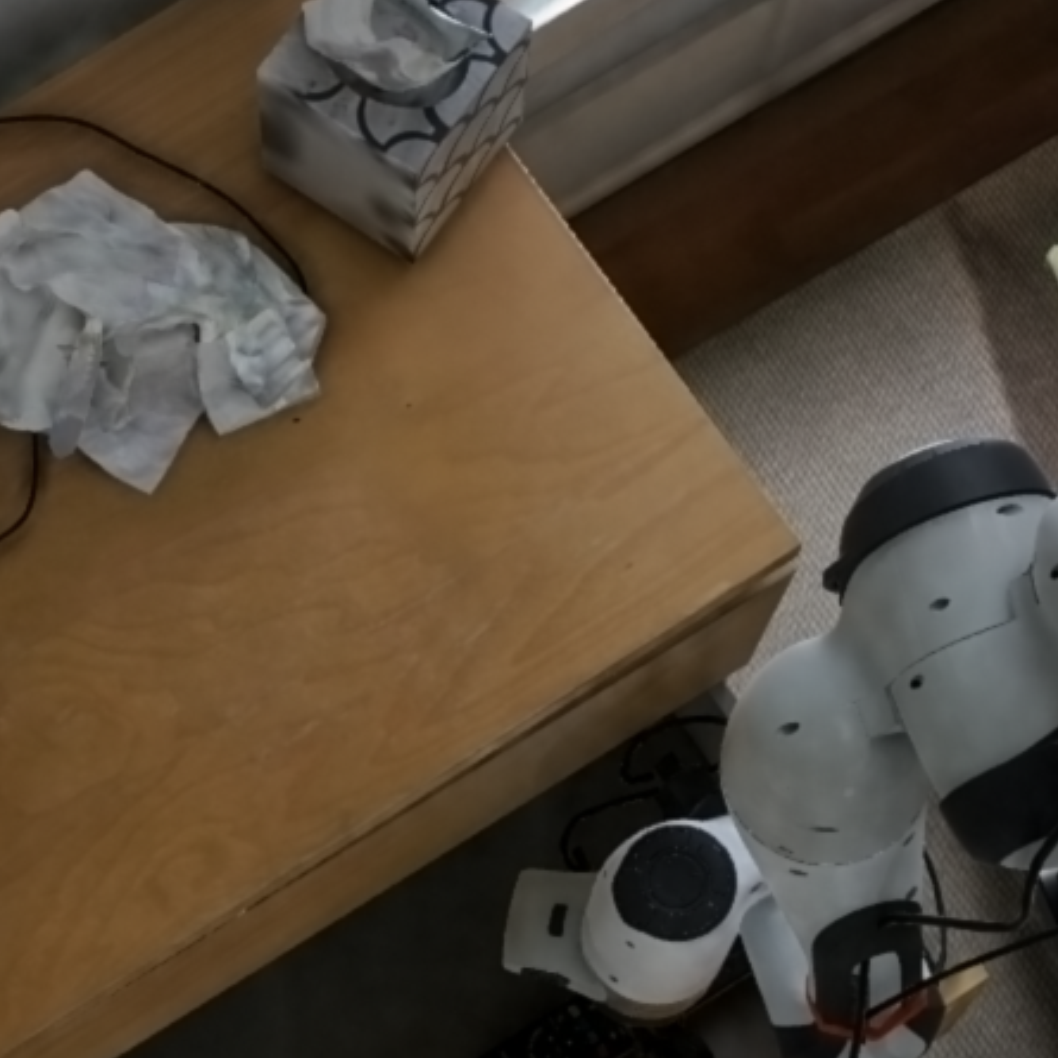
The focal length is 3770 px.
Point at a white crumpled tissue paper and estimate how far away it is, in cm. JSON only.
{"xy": [105, 402], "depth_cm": 212.5}
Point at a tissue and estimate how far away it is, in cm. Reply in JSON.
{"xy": [398, 63], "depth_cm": 205.6}
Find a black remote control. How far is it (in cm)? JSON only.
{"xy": [581, 1028], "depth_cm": 248.1}
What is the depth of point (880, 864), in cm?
199.6
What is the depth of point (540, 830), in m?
2.56
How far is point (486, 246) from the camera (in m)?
2.20
